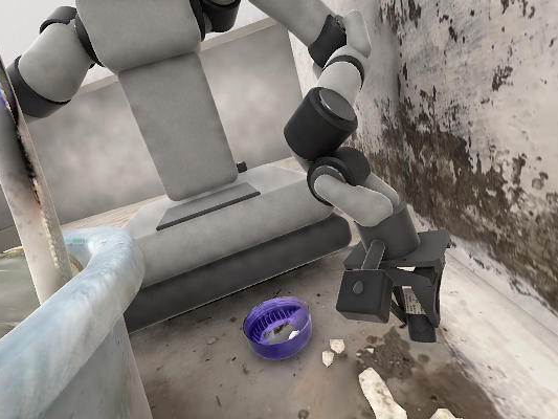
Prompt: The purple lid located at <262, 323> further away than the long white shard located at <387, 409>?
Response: yes

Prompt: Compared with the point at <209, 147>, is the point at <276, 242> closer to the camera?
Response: yes

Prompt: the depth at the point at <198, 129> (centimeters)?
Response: 56.6 cm

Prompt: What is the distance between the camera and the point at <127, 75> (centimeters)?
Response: 51.0 cm

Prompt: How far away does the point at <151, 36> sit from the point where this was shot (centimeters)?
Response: 48.2 cm

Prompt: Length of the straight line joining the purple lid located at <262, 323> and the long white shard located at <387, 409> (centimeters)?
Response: 22.1 cm

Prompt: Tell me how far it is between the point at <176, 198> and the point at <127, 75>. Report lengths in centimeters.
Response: 25.7 cm

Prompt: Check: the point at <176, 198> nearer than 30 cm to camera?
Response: no

